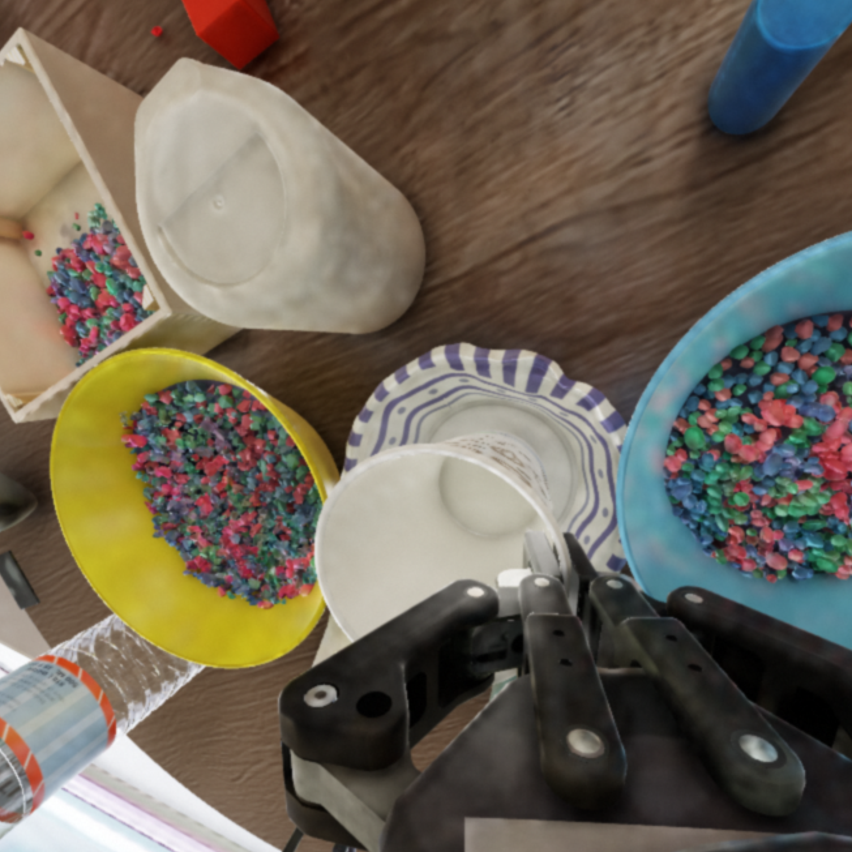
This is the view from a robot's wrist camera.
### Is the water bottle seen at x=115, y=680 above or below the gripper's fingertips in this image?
Below.

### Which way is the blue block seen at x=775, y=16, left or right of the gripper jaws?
Right.

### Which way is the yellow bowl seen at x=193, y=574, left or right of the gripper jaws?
Left.

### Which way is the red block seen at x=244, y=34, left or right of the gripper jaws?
Left.

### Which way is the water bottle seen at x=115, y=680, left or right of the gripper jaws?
Left.

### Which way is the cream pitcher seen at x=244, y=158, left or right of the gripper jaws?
Left.

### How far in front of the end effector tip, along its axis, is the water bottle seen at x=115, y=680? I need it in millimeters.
53 millimeters.

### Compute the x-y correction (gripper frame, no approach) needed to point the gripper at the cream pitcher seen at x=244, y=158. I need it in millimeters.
Left 101 millimeters, then up 132 millimeters.

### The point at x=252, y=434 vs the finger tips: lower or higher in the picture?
Higher.

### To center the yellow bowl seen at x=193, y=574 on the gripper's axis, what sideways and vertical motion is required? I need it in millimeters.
Left 204 millimeters, then down 67 millimeters.

